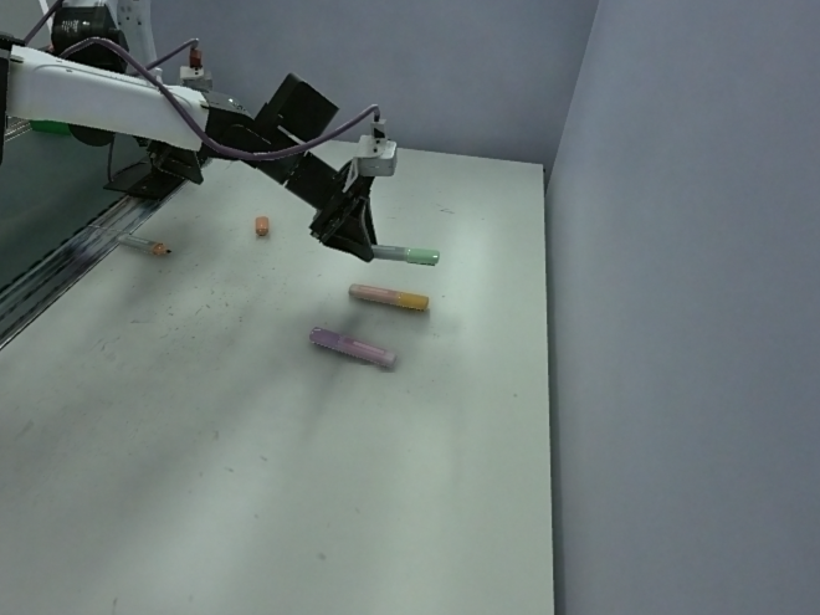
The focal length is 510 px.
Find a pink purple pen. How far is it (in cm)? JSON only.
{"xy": [379, 355], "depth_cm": 65.8}
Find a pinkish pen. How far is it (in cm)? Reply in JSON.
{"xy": [375, 293], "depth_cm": 75.4}
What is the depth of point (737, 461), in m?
0.246
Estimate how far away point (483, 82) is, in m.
1.075
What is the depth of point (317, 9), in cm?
108.7
